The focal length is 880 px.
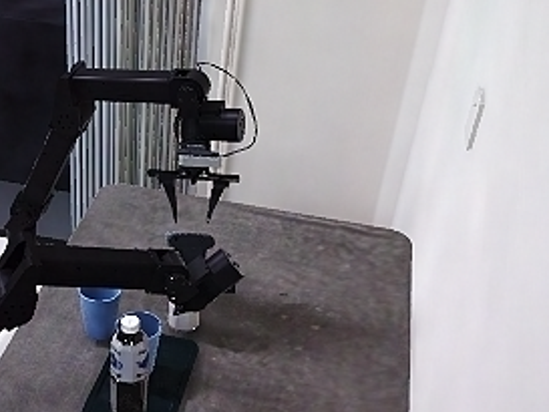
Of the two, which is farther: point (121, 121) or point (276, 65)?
point (121, 121)

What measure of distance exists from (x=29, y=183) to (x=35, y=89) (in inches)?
63.49

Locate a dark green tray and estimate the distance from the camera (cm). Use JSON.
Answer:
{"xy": [181, 352], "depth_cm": 167.5}

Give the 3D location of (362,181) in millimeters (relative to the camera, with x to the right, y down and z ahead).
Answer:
(272, -73, 2730)

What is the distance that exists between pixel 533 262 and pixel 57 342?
1010mm

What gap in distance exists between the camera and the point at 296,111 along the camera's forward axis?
2.638 m

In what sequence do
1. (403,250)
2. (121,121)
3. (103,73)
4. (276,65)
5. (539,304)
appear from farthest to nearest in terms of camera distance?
(121,121)
(276,65)
(403,250)
(103,73)
(539,304)

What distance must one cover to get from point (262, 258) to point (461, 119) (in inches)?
21.42

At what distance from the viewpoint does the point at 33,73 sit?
128.01 inches

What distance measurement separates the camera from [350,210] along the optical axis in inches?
109.75

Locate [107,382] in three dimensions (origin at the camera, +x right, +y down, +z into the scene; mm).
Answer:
(-306, 324, 1586)

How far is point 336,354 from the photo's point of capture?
1733 millimetres

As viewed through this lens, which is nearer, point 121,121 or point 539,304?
point 539,304

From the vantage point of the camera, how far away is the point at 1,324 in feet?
4.287

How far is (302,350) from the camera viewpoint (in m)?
1.731

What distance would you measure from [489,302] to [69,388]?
0.802 metres

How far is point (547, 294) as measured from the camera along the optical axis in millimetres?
891

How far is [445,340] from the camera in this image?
1416 millimetres
